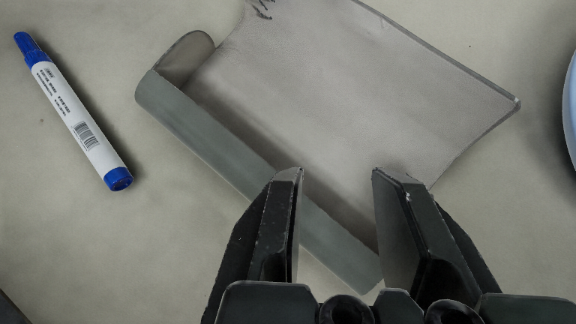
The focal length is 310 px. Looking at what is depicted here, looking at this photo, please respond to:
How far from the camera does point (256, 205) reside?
82 mm

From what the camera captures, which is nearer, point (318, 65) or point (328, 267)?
point (328, 267)

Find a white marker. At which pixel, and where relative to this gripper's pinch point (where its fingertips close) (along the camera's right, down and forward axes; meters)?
(101, 150), offset (-0.119, -0.013, 0.059)

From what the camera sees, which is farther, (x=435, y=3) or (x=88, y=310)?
(x=435, y=3)

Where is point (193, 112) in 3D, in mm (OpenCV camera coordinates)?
(-47, -24, 155)

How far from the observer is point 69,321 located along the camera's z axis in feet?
0.529

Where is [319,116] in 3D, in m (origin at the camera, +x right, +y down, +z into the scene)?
(0.018, -0.026, 0.180)

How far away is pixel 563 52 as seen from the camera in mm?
184

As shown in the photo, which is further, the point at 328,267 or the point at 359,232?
the point at 359,232

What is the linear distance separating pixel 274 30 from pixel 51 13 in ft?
0.523

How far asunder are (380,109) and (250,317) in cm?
15.9

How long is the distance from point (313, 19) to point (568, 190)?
162 mm

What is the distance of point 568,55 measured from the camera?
18.4 centimetres

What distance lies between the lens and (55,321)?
162 millimetres

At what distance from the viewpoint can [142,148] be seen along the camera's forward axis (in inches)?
7.25

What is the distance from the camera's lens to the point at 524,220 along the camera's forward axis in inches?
6.35

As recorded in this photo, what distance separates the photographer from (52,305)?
164 millimetres
